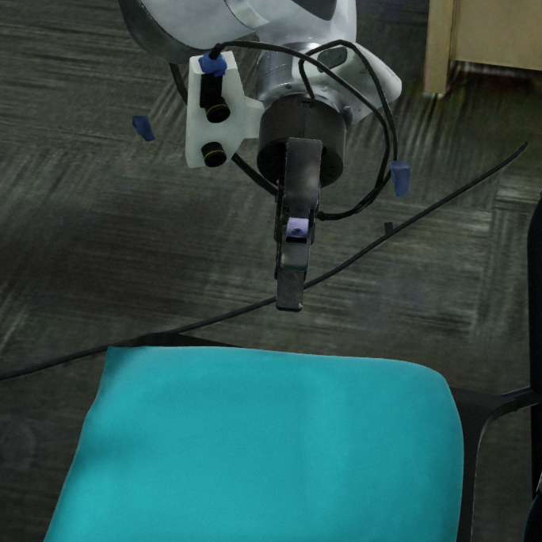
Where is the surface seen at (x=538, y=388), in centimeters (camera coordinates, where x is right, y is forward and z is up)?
(23.5, 132.5, -10.3)

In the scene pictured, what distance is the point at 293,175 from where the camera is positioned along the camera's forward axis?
120.5cm

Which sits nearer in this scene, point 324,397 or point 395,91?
point 324,397

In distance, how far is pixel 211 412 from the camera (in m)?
1.162

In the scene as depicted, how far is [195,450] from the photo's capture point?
1128 mm

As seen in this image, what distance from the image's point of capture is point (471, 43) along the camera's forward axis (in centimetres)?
263.1

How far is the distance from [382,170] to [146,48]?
0.236 m

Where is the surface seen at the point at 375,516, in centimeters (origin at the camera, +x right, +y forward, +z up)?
(7.5, 108.2, -17.6)

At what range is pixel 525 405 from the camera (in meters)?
1.328

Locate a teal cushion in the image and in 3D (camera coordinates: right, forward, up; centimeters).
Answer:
[257, 473], at (-1.0, 111.0, -14.9)

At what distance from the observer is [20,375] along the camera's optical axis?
2010 millimetres

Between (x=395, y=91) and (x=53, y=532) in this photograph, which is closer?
(x=53, y=532)

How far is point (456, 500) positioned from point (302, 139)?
1.026 feet

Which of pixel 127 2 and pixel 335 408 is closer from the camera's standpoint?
pixel 335 408

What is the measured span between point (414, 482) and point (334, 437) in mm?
68

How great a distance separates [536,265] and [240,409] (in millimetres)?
283

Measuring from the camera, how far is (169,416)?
3.796ft

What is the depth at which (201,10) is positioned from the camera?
1293 mm
